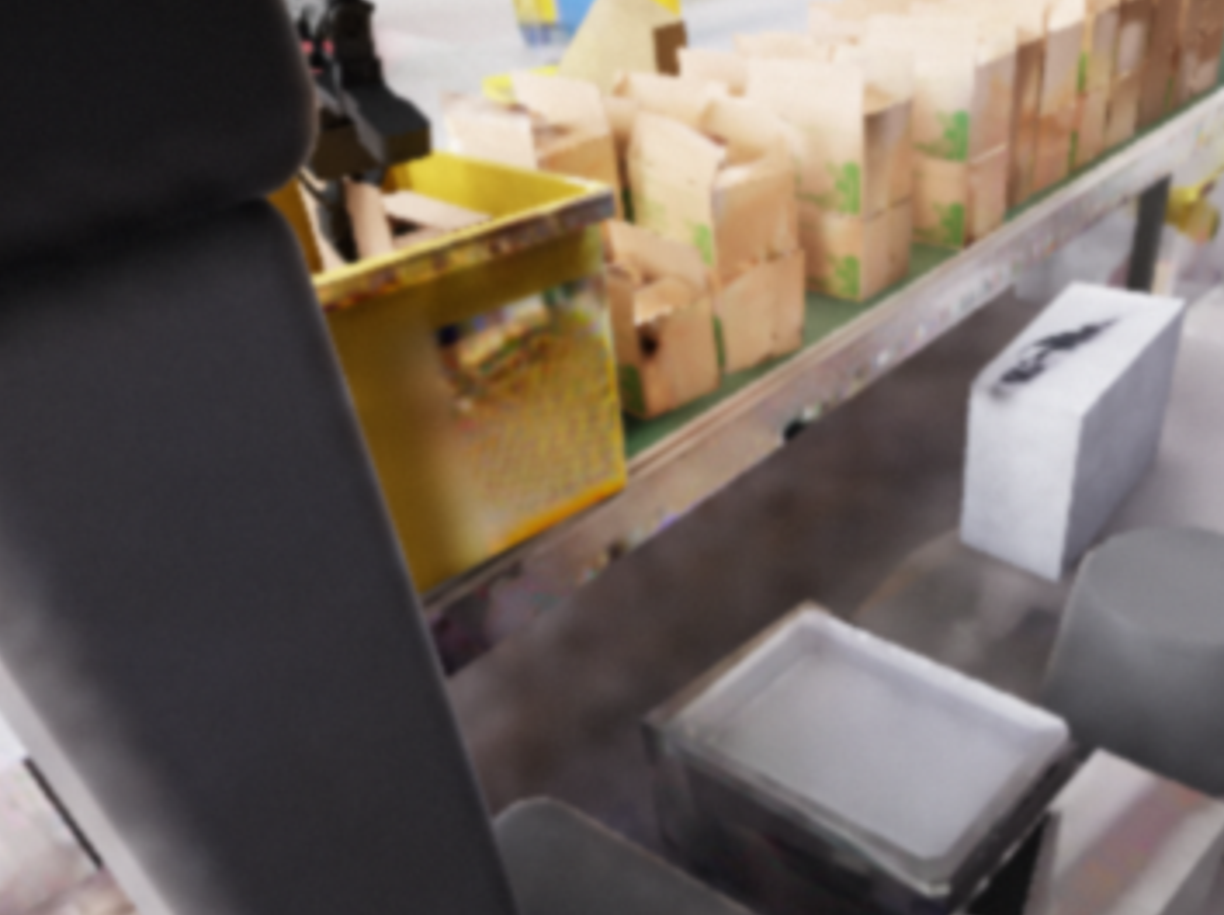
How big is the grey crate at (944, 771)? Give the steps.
Physical size: about 32.0 cm
Opposite edges: (735, 665), (1012, 817)
Size in the image = sqrt((1012 - 735)^2 + (817 - 665)^2) = 316 px
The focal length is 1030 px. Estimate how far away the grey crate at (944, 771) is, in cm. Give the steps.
Distance from the camera = focal length * physical size / size in the image = 1030 * 32.0 / 316 = 104.3 cm
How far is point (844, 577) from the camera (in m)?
1.57
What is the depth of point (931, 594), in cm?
152.3
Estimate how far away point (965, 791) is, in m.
0.96
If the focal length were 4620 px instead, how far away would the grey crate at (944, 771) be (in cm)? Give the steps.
Distance from the camera = focal length * physical size / size in the image = 4620 * 32.0 / 316 = 467.8 cm
